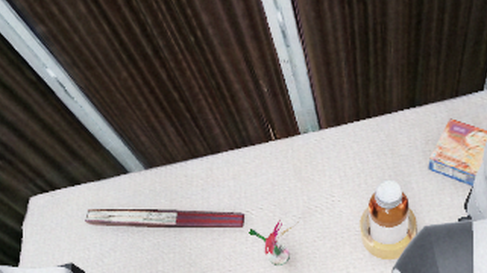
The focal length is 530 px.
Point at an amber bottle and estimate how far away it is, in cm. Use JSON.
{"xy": [396, 223], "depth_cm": 82.8}
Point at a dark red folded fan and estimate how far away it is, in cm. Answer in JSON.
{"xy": [129, 217], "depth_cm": 104.2}
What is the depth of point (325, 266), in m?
0.94
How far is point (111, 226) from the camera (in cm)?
106.4
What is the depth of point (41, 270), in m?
0.49
